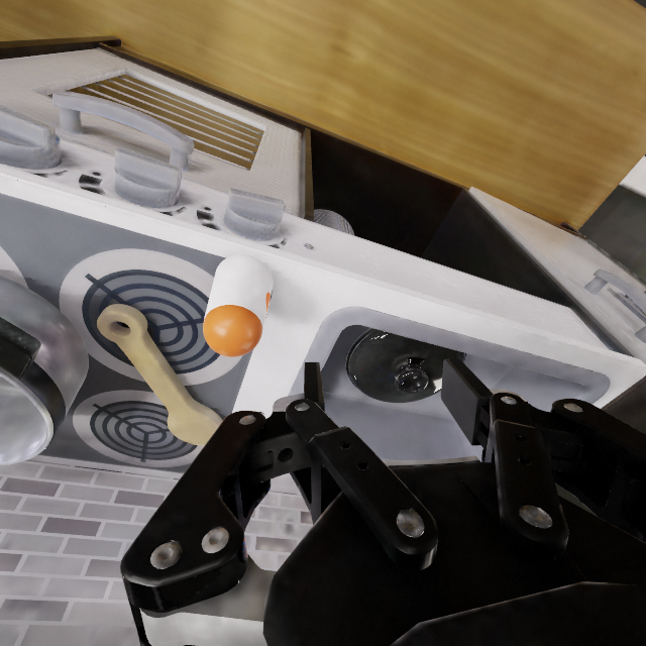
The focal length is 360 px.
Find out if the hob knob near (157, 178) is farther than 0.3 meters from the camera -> No
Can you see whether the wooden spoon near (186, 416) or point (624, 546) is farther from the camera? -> Farther: the wooden spoon near (186, 416)
